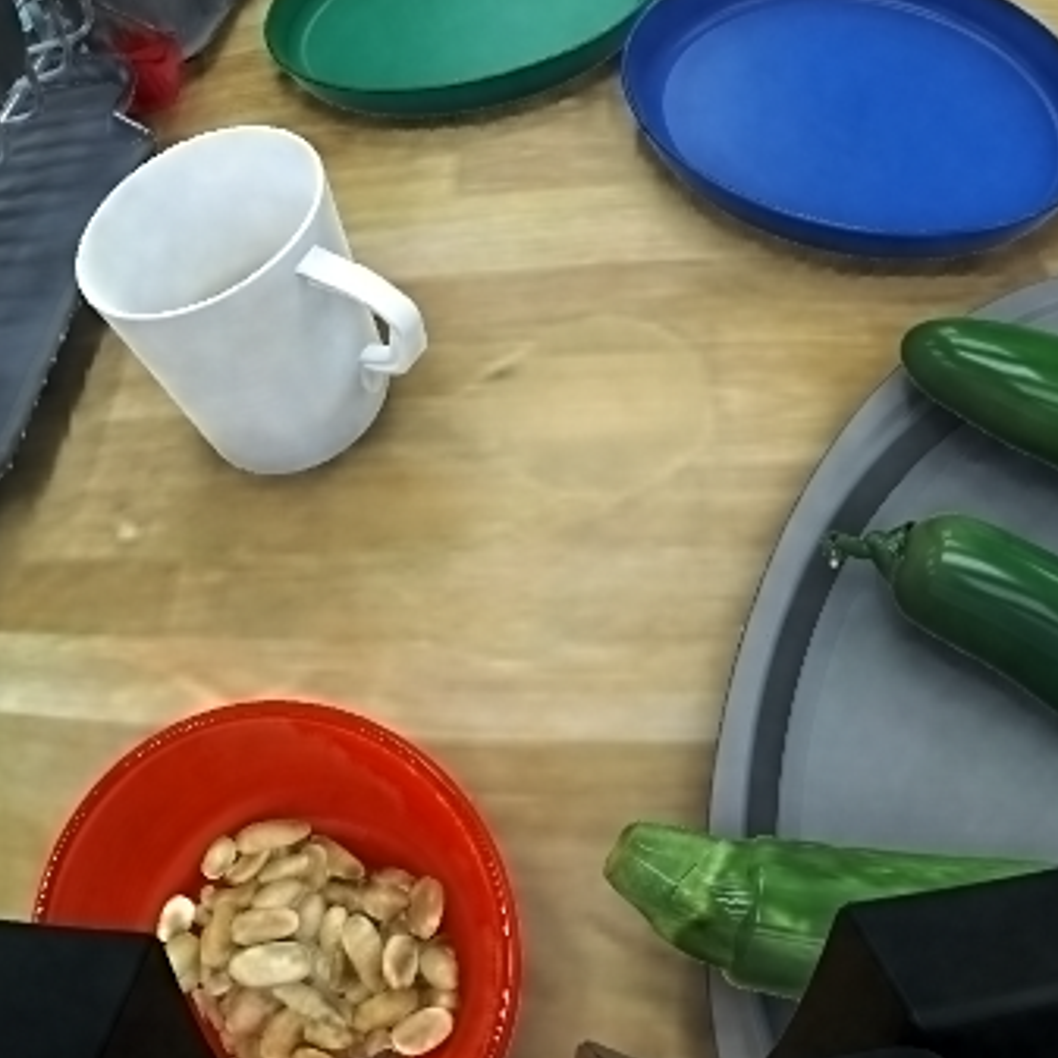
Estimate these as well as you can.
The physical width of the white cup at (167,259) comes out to 0.065 metres.
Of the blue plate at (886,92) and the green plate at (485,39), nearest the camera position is the blue plate.
